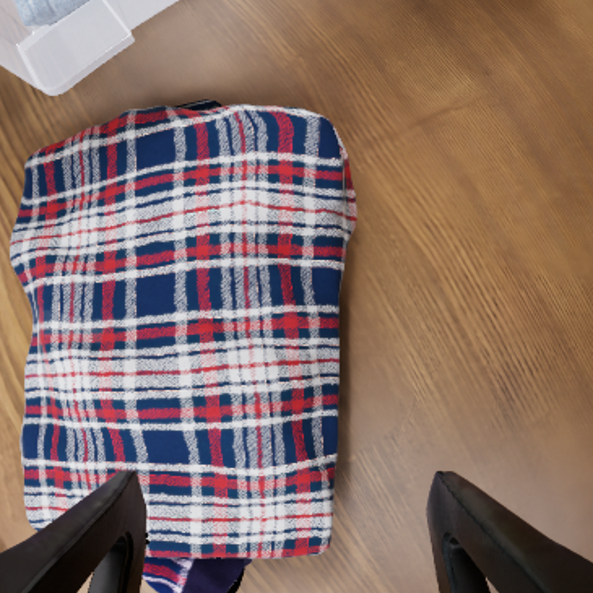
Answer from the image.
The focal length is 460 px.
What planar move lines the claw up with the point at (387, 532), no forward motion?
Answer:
right by 59 mm, down by 137 mm
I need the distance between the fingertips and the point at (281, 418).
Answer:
108 mm
